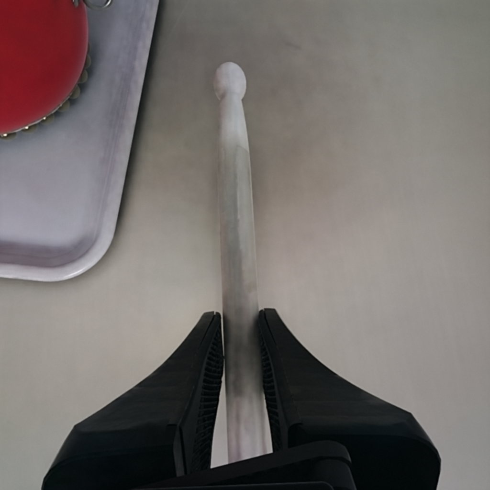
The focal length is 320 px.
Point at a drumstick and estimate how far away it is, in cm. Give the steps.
Position in the image: (235, 276)
Opposite edges: (220, 263), (255, 261)
Size in pixels = sqrt((255 - 220)^2 + (263 - 261)^2) = 35 px
Real size: about 1.4 cm
Depth = focal length * real size / size in pixels = 320 * 1.4 / 35 = 12.8 cm
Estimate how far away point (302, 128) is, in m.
0.22
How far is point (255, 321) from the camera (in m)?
0.12
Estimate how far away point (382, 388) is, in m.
0.18
